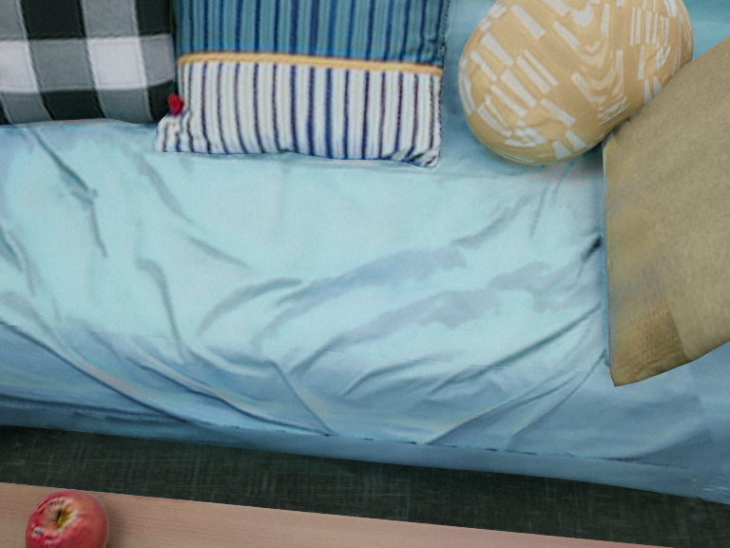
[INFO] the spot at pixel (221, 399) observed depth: 1010 mm
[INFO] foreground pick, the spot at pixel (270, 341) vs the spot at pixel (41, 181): the spot at pixel (270, 341)
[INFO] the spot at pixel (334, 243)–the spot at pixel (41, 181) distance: 471 mm
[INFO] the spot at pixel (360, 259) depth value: 984 mm
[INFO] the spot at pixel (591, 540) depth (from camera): 728 mm
